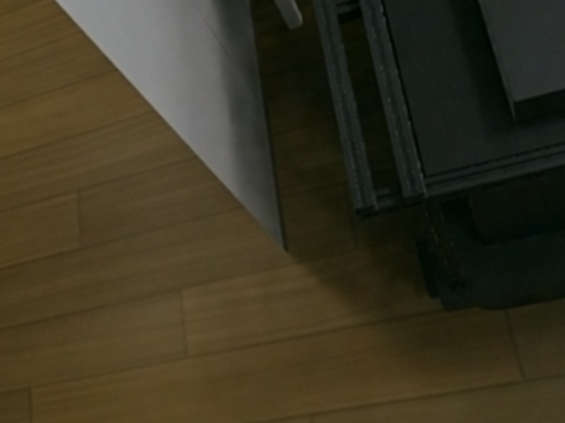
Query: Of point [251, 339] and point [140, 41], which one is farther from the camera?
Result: point [251, 339]
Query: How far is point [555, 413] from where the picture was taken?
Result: 1.82m
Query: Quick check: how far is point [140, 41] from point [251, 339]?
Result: 0.91m
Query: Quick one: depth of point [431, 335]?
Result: 1.95m
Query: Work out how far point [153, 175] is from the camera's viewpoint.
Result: 2.31m
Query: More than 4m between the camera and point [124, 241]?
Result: no
